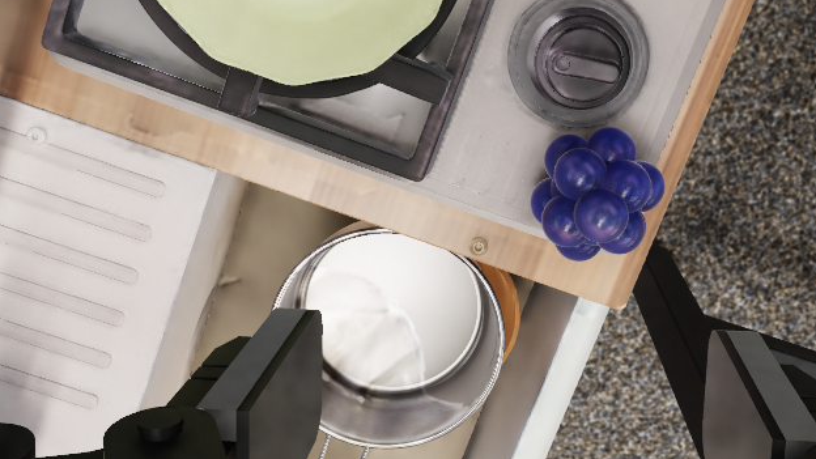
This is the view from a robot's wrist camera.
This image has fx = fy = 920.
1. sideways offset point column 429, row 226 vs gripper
0.036 m to the left
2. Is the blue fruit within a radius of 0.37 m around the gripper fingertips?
yes
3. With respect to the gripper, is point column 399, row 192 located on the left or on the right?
left
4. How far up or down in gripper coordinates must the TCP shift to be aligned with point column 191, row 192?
0.017 m down
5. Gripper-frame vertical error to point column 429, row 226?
0.031 m down
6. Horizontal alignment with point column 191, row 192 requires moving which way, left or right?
left
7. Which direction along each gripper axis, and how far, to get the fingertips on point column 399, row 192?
0.047 m to the left, 0.017 m down and 0.192 m forward
